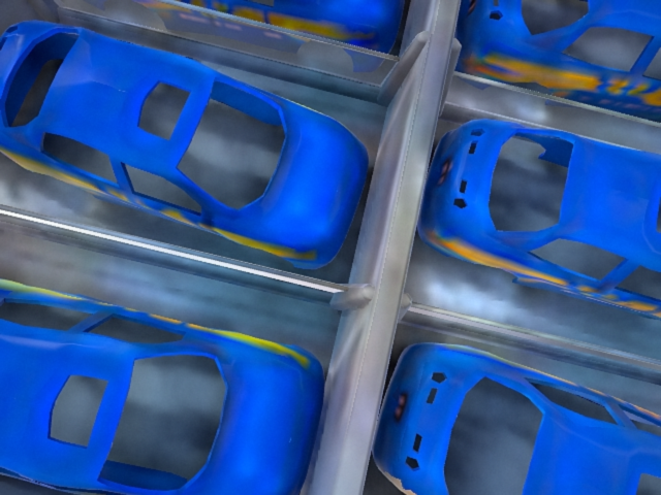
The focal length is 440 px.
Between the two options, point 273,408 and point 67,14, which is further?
point 67,14

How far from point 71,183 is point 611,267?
193 mm

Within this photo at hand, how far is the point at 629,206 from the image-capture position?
0.13 m

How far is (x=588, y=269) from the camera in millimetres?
163

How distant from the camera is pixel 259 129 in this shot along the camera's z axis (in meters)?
0.16

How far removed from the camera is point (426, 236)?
0.15m

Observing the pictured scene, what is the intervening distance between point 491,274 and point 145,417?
13.0cm

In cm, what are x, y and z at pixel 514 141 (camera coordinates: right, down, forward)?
(7.2, -4.2, 17.1)

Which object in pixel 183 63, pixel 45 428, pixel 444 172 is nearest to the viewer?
pixel 45 428

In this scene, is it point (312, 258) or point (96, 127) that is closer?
point (96, 127)

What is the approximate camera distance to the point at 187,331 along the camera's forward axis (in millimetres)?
128

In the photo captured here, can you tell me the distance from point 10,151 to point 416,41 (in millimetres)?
130

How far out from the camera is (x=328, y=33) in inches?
6.03

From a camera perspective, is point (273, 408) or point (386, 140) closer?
point (273, 408)

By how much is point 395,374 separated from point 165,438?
78mm

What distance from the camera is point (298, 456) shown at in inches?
5.00

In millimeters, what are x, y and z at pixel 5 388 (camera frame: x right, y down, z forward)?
(-79, 34, 105)

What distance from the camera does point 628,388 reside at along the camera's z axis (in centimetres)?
15.6

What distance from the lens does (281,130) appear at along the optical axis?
16.5 cm

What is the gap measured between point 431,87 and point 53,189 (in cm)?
13.3

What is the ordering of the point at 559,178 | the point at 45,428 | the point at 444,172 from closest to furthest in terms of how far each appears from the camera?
the point at 45,428 < the point at 444,172 < the point at 559,178

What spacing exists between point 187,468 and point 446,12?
16.5cm

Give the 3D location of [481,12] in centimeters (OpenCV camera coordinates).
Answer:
(5.3, -8.2, 15.2)
